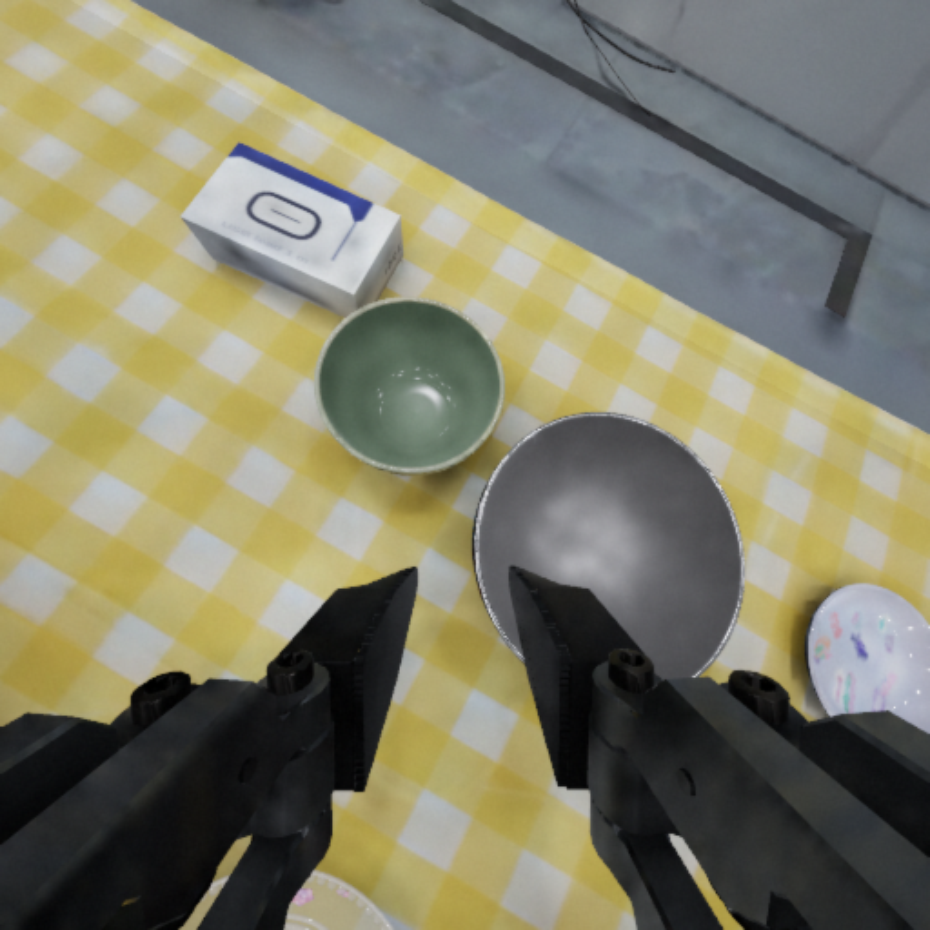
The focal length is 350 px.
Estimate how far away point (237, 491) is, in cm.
20.1
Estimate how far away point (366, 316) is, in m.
0.181
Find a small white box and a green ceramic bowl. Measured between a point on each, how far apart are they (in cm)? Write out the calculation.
Small white box: at (309, 257), depth: about 20.1 cm
Green ceramic bowl: at (395, 395), depth: about 21.8 cm
Offset in the image plane: about 9.0 cm
Depth offset = 21.8 - 20.1 = 1.7 cm
Straight-line distance = sqrt(offset in the image plane^2 + depth offset^2) = sqrt(9.0^2 + 1.7^2) = 9.2 cm
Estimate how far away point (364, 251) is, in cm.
20.6
